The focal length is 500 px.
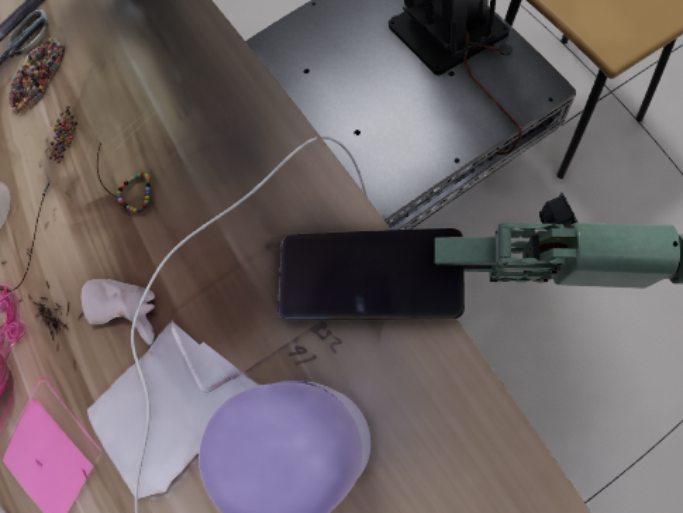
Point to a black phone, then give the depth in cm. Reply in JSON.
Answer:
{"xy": [306, 278], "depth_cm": 44.4}

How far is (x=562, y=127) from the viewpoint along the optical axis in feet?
3.974

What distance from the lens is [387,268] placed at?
433 millimetres

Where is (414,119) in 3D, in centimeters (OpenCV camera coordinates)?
(13.3, -25.5, 88.9)

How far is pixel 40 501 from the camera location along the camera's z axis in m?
0.453

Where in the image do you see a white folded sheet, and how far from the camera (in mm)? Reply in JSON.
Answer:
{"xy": [180, 413], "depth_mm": 445}

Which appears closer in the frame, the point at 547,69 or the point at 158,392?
the point at 158,392

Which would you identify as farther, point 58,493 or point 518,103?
point 518,103

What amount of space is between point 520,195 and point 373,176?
0.501 meters

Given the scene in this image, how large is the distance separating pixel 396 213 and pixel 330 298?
45.1 cm

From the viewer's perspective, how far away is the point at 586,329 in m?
1.076

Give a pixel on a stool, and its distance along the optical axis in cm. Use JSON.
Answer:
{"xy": [616, 21], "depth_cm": 76.8}

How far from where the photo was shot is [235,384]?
0.442 meters

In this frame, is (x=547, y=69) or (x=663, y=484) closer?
(x=547, y=69)

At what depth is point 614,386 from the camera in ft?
3.371

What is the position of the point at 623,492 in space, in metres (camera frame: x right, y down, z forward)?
(0.671, 0.557, 0.957)

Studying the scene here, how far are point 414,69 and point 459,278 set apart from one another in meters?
0.630

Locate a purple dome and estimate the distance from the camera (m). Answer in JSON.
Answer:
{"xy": [295, 464], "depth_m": 0.276}

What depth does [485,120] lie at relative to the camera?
34.00 inches

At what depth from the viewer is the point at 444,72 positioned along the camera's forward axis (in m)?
0.901

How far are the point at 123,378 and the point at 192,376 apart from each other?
8.2 cm
